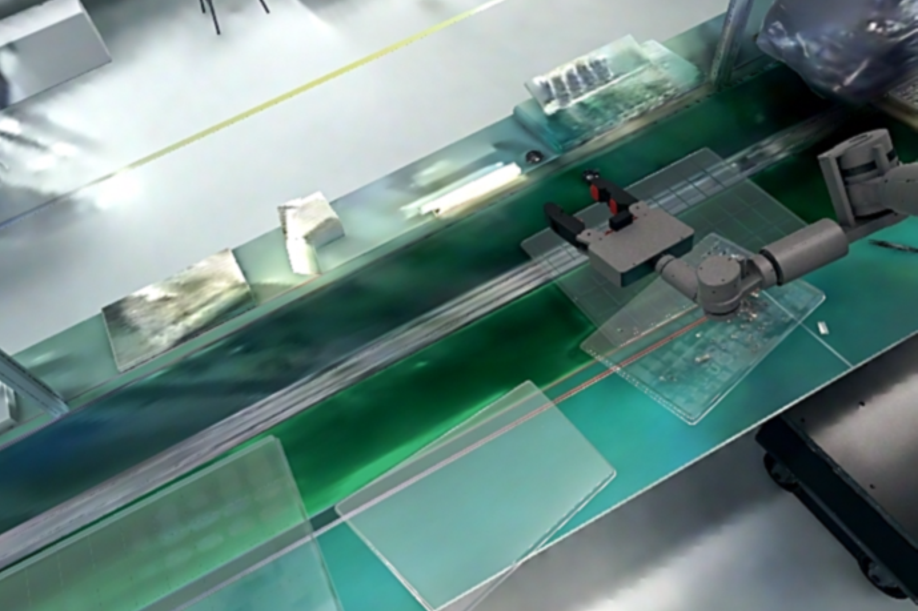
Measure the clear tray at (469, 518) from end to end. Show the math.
Physical size: about 45.9 cm
Opposite edges: (390, 570), (560, 411)
Apparent size = sqrt((560 - 390)^2 + (570 - 411)^2) = 233 px
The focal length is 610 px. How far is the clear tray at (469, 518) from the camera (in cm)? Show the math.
Depth = focal length * physical size / apparent size = 610 * 45.9 / 233 = 120.2 cm
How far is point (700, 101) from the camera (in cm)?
168.0
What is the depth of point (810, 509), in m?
1.74
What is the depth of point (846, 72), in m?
1.41
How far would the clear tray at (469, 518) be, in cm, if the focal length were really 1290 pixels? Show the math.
Depth = focal length * physical size / apparent size = 1290 * 45.9 / 233 = 254.1 cm
